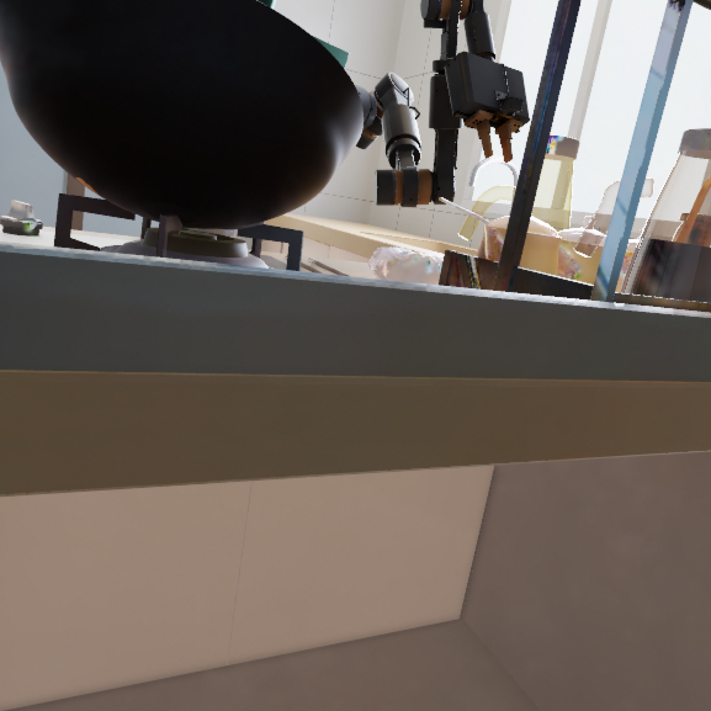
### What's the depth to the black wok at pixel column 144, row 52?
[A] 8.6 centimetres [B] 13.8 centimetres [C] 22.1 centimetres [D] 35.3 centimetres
D

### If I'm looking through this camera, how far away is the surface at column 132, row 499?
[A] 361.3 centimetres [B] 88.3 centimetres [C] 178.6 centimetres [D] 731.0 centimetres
B

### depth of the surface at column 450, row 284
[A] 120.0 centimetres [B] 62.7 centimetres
B

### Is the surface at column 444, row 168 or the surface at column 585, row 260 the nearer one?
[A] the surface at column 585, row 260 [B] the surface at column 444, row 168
A

